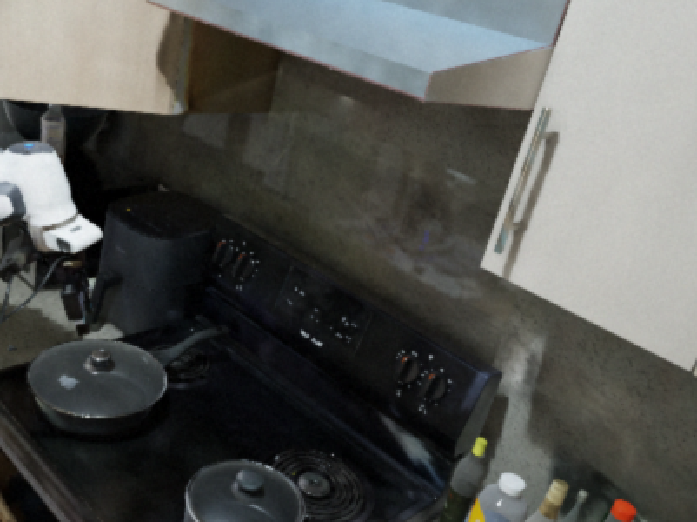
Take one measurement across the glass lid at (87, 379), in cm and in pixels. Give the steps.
Real size ≈ 26.2 cm
Edges: (26, 379), (166, 379)
Size in pixels = 166 − 26 = 140 px
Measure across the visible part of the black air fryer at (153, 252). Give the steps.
Real size ≈ 24.9 cm
Edges: (102, 246), (203, 258)
Size in pixels = √((203 − 102)² + (258 − 246)²) = 102 px
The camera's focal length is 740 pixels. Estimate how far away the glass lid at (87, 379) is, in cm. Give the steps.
Depth = focal length × real size / size in pixels = 740 × 26.2 / 140 = 138.5 cm
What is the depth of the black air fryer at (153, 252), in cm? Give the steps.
Depth = focal length × real size / size in pixels = 740 × 24.9 / 102 = 180.6 cm
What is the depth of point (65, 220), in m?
1.262
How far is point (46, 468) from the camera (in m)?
1.282
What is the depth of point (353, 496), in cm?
139.3
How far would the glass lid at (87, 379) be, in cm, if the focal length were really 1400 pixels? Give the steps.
Depth = focal length × real size / size in pixels = 1400 × 26.2 / 140 = 262.0 cm
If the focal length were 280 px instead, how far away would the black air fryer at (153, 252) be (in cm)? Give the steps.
Depth = focal length × real size / size in pixels = 280 × 24.9 / 102 = 68.4 cm
